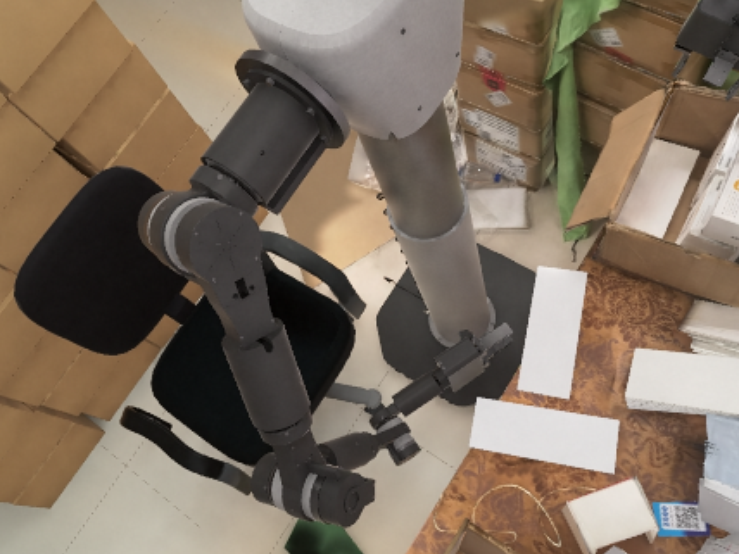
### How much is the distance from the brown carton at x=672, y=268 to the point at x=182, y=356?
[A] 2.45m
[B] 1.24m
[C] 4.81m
B

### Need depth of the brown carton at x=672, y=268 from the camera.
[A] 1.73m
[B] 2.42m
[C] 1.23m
C

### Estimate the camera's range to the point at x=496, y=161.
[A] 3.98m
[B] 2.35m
B

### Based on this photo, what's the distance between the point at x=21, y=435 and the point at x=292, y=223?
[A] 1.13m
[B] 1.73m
A

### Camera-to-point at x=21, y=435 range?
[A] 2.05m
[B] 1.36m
A

